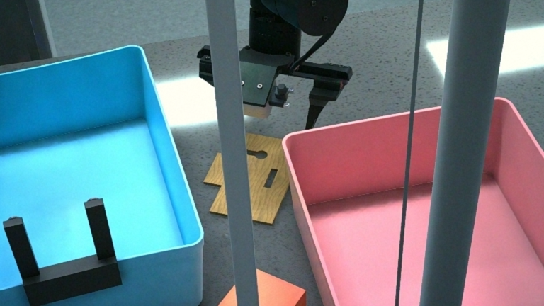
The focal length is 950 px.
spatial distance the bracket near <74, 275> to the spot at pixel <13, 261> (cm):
18
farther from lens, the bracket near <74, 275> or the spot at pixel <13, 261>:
spot at pixel <13, 261>
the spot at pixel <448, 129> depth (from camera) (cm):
42
